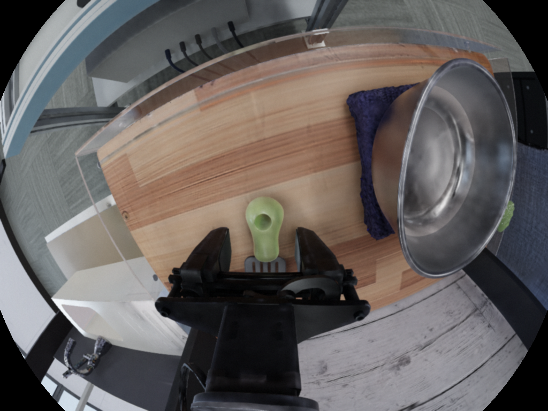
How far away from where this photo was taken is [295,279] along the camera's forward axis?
0.081 meters

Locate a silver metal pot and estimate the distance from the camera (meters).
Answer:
(451,189), 0.114 meters

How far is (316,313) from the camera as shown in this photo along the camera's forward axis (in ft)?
0.250

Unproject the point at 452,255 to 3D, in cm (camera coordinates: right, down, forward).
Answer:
(11.5, 3.2, 9.1)

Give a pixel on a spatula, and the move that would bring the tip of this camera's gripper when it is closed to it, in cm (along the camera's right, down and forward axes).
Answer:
[260, 225], offset (-0.1, -1.3, -1.5)

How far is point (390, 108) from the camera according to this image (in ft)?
0.271

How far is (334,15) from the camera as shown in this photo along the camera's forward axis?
10.71 inches

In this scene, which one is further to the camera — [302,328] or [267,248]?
[267,248]

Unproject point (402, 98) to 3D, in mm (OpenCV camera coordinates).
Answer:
(61, -51, 73)

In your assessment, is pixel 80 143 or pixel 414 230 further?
pixel 80 143

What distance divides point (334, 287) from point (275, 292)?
0.099ft

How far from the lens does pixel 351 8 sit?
1.399ft

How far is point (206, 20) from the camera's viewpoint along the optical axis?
0.266 metres

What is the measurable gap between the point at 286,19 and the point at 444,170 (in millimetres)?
464

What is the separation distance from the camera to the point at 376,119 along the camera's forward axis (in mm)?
98

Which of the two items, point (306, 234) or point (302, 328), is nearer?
point (302, 328)

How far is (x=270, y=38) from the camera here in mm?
488

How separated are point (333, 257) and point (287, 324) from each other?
47 millimetres

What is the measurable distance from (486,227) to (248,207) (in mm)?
166
